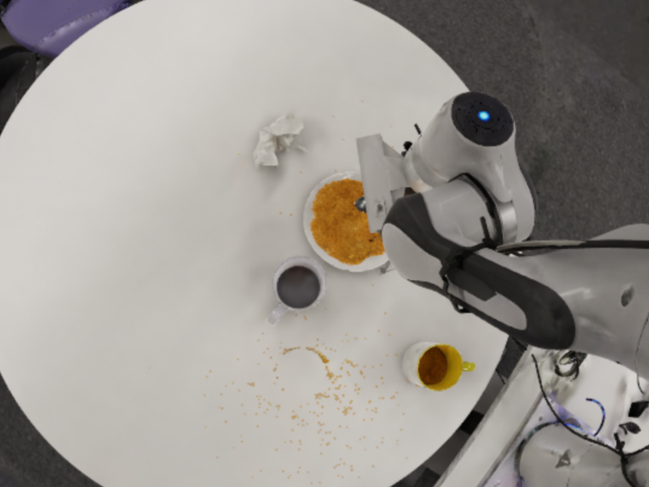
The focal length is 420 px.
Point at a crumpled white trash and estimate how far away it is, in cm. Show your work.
Location: (278, 133)
Edges: (253, 151), (300, 131)
Span in the image = √((300 − 253)² + (151 − 131)²) = 51 px
Actual span ≈ 9.6 cm
Depth = focal length × actual span ÷ span in the image = 420 × 9.6 ÷ 51 = 79.1 cm
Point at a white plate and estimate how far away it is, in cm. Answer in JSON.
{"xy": [335, 262], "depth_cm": 75.5}
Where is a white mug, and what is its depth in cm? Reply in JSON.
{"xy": [448, 366], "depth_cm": 70.4}
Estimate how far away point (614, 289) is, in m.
0.238
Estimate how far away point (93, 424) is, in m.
0.610
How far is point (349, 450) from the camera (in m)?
0.671
